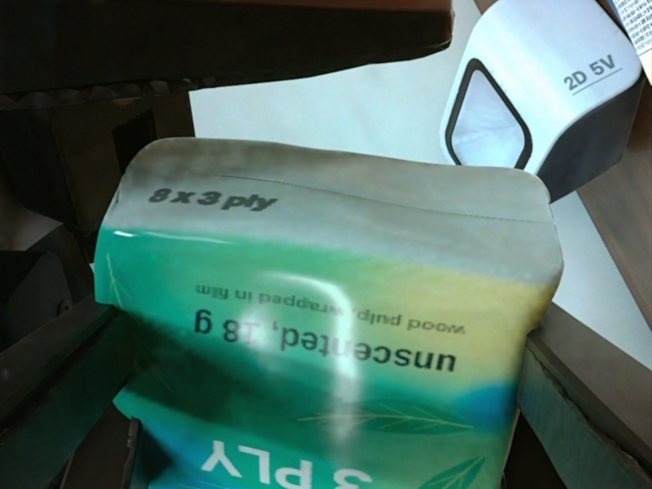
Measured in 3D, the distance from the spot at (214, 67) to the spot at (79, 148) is 10 centimeters.
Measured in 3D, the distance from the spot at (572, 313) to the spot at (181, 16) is 54 centimeters.
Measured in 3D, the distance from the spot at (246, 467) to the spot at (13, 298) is 6 centimeters.
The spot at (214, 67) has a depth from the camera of 7 centimeters.
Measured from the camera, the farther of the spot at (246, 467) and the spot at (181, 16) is the spot at (246, 467).
